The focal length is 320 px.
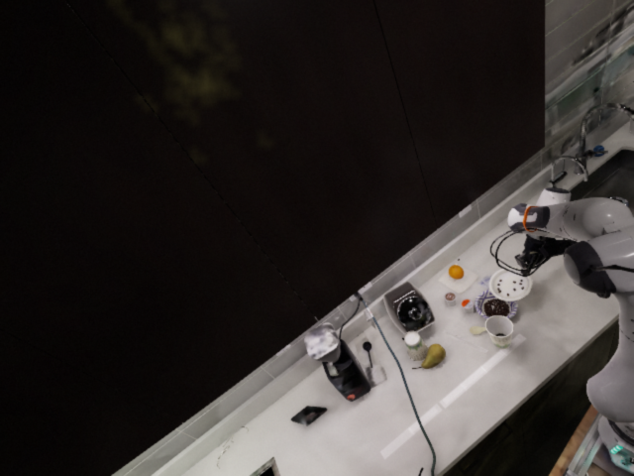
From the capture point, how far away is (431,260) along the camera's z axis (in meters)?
1.485

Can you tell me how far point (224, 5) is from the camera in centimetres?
48.7

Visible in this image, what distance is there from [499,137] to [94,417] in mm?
1204

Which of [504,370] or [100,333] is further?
[504,370]

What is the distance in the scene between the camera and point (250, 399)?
137.8cm

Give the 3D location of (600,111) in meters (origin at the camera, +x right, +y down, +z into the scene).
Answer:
(1.402, -0.624, 1.580)

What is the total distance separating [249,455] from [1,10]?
1497 mm

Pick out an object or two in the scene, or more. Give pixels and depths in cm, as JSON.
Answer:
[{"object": "white plate", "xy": [509, 285], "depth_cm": 126.7}, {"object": "green pear", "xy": [432, 354], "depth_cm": 123.0}, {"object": "black coffee grinder", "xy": [347, 367], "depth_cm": 116.2}, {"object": "white napkin", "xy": [468, 276], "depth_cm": 146.0}]

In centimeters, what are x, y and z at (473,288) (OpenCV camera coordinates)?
(68.8, 22.1, 141.0)

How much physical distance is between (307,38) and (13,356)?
0.771 metres

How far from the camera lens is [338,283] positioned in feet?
2.775

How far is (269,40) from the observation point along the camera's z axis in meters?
0.533

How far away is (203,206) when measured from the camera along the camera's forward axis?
60.5cm

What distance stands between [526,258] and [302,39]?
3.634ft

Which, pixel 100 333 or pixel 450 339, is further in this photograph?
pixel 450 339

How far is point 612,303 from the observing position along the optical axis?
44.74 inches

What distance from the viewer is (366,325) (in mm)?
1481

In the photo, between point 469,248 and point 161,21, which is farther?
point 469,248
